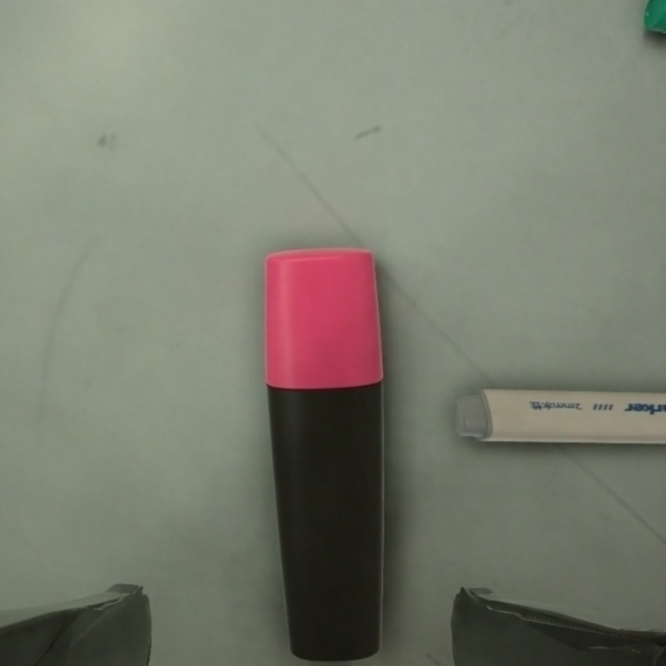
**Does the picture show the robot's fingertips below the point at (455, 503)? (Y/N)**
Y.

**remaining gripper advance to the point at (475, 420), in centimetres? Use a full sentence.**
The point at (475, 420) lies ahead of the gripper tips, along the gripper axis, by 4.0 centimetres.

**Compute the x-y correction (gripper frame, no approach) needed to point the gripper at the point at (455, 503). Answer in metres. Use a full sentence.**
To line the gripper up with the point at (455, 503) in its own frame, it should move 0.040 metres to the right and 0.021 metres down.

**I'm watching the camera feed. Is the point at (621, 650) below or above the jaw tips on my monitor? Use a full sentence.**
The point at (621, 650) appears below the jaw tips in the photo.

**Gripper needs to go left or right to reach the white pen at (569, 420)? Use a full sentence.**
The side of the gripper that the white pen at (569, 420) is on is the right.

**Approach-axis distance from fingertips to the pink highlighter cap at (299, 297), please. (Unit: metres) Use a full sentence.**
The along-axis distance from the fingertips to the pink highlighter cap at (299, 297) works out to 0.042 metres.

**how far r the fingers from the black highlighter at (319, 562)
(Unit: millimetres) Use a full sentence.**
Measured from the fingertips, the black highlighter at (319, 562) is 40 millimetres away.

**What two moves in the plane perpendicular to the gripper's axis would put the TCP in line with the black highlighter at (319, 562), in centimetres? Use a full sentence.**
The alignment correction needed for the black highlighter at (319, 562) in the gripper's frame is 0.4 centimetres to the right and 2.6 centimetres down.

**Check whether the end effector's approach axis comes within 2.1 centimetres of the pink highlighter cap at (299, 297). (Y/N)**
N

